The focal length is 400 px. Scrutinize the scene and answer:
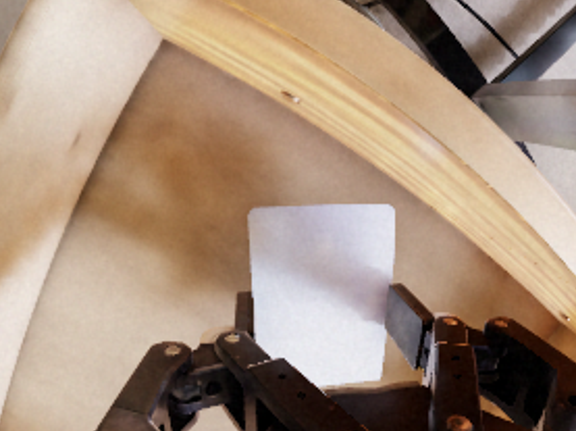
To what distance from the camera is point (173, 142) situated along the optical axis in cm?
18.6

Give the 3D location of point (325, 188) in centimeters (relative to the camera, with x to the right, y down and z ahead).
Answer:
(1.9, -1.4, 20.0)

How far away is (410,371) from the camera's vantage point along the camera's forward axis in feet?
0.762

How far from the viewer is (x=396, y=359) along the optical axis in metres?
0.228

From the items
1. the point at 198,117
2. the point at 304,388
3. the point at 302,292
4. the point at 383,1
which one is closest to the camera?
the point at 304,388

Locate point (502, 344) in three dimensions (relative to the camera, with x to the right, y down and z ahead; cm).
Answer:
(7.3, 4.1, 11.5)

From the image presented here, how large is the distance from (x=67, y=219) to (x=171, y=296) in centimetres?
7.0

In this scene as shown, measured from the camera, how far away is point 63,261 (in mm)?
192

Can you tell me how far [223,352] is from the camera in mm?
110

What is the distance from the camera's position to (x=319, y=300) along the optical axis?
6.48 inches

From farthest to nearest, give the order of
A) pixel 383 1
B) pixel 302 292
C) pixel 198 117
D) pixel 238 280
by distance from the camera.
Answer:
pixel 383 1 > pixel 238 280 > pixel 198 117 > pixel 302 292

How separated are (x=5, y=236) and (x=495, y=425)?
160 mm

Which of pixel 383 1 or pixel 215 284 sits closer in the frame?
pixel 215 284

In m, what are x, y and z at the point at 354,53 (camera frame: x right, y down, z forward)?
(0.013, -0.031, 0.070)

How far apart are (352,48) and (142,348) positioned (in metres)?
0.201

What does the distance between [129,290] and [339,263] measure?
0.380ft

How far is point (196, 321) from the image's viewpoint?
0.208 metres

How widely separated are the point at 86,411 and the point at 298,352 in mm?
161

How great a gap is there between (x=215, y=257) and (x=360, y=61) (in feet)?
0.490

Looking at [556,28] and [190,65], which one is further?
[556,28]

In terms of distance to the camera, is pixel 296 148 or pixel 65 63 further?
pixel 296 148

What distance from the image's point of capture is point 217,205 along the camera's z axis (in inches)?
7.69

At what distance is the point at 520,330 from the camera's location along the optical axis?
0.116m
